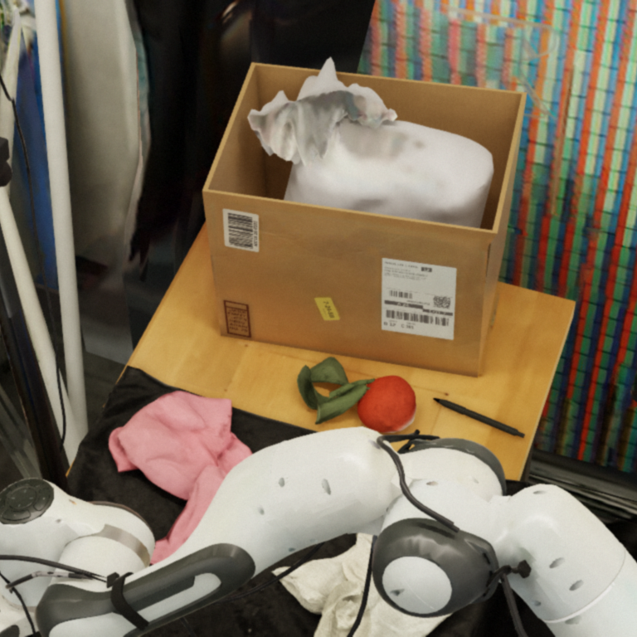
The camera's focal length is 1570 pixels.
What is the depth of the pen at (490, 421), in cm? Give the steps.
True size: about 14.0 cm
Opposite edges: (433, 398), (524, 436)
Apparent size = sqrt((524 - 433)^2 + (436 - 398)^2) = 99 px
Distance from the camera = focal length * true size / apparent size = 1570 * 14.0 / 99 = 222.0 cm
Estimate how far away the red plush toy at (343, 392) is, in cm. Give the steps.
True size: about 17.1 cm
Opposite edges: (297, 387), (415, 401)
Apparent size = sqrt((415 - 297)^2 + (401 - 387)^2) = 119 px
Distance from the camera = focal length * true size / apparent size = 1570 * 17.1 / 119 = 225.6 cm
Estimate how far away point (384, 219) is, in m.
2.04
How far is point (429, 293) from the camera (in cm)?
213.2
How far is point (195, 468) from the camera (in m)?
2.12
